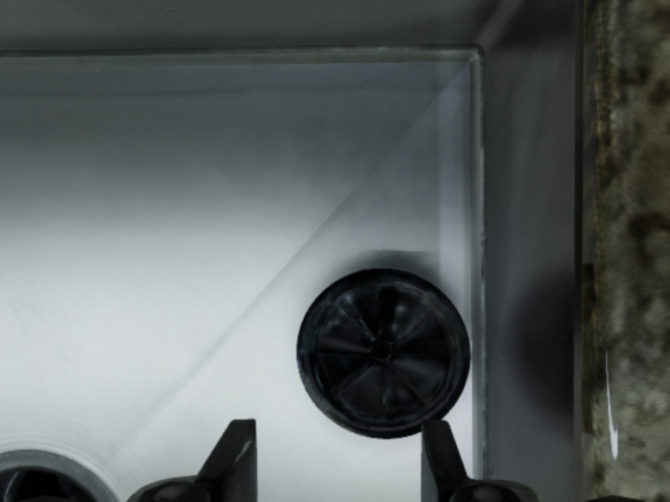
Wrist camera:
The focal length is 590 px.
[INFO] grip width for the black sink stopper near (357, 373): 8.8 centimetres
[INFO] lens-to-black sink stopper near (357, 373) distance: 30.3 centimetres
